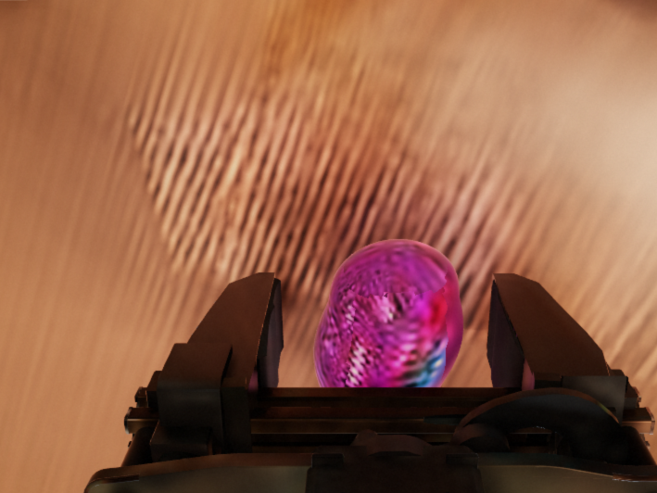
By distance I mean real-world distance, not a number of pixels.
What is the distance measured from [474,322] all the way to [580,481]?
2.85 inches

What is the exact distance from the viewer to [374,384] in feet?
0.50

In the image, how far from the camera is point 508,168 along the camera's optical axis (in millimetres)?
166

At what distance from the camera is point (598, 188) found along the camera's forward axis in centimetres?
16.8

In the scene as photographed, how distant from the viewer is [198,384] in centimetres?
12.9

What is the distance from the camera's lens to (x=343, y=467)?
0.11 m

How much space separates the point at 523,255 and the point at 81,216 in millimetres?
113

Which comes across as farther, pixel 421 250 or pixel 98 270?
pixel 98 270

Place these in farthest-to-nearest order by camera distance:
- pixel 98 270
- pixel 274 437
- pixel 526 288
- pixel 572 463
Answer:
pixel 98 270 → pixel 526 288 → pixel 274 437 → pixel 572 463

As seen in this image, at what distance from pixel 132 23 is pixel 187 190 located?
0.135 feet

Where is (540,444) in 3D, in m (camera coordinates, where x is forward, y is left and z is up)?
(0.135, -0.041, -0.038)

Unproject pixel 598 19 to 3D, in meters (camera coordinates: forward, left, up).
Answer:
(0.151, -0.061, 0.051)

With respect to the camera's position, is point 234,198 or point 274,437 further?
point 234,198

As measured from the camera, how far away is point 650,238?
0.17 m

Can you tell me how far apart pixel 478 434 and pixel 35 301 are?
0.13 m

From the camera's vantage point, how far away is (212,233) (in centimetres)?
17.8

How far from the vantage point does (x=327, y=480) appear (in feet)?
0.36
